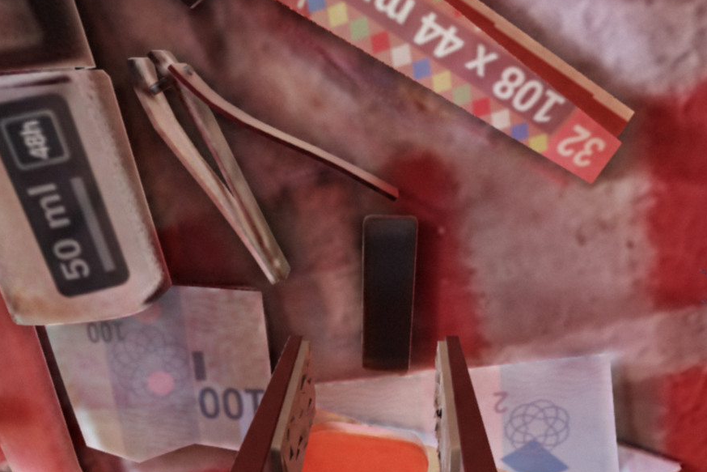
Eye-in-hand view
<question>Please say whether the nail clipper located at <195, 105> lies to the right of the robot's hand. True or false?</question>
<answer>False</answer>
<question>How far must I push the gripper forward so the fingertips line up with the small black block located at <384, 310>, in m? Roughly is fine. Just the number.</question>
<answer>0.03</answer>
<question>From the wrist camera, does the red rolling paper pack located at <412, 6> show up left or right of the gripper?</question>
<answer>right</answer>
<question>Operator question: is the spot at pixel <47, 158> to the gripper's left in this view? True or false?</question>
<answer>True</answer>
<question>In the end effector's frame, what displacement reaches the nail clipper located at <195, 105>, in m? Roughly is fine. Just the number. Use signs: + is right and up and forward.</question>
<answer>(-0.05, 0.07, 0.03)</answer>
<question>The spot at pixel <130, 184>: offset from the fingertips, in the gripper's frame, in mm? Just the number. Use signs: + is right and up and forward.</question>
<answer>(-68, 46, 25)</answer>
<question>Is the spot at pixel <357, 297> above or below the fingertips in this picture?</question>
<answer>Above</answer>
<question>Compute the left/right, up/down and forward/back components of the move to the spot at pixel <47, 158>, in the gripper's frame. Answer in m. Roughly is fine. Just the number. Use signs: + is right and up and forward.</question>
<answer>(-0.08, 0.06, 0.01)</answer>
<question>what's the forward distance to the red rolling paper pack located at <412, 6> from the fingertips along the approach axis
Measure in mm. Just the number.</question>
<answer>37</answer>
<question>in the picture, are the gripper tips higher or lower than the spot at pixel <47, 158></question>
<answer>Lower</answer>
